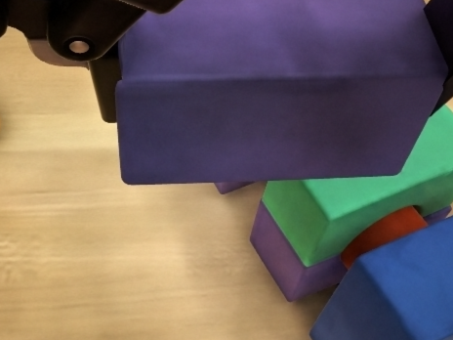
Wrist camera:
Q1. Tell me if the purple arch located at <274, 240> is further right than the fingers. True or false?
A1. true

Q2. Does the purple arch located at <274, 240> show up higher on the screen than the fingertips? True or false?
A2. false

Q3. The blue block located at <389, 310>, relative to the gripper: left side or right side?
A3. right

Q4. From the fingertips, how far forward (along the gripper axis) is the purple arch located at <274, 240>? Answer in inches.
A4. 4.2 in

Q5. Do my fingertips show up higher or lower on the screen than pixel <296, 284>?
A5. higher

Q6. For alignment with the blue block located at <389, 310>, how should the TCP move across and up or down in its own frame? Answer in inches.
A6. right: 1.9 in and down: 2.1 in

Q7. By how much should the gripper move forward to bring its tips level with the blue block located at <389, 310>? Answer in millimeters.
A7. 45 mm

